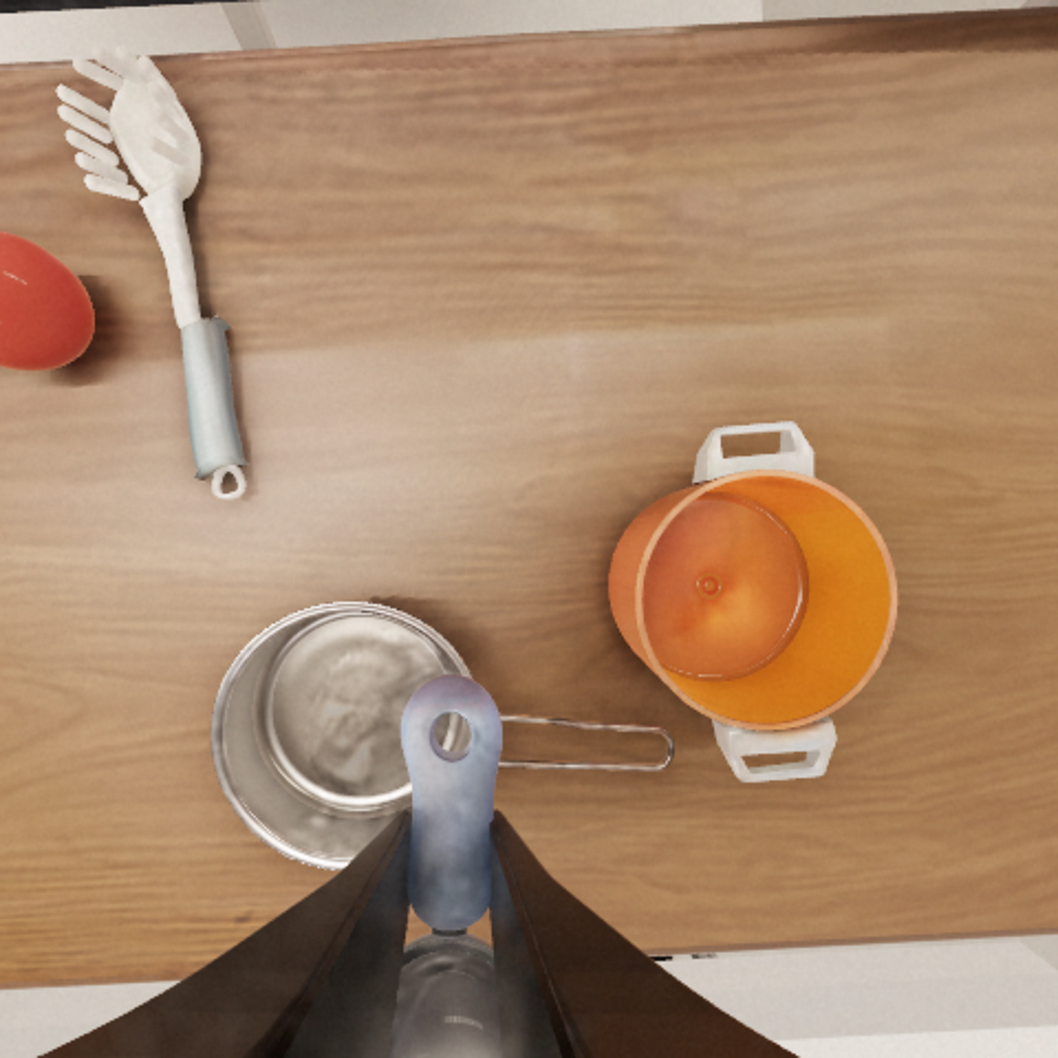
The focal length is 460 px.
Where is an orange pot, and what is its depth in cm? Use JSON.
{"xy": [717, 560], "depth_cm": 18.5}
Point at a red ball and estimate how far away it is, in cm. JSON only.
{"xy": [34, 300], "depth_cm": 15.5}
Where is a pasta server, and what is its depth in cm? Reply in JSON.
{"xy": [139, 135], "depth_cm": 18.2}
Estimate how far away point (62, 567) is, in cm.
19.0
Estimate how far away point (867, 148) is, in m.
0.19
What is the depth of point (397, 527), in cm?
19.0
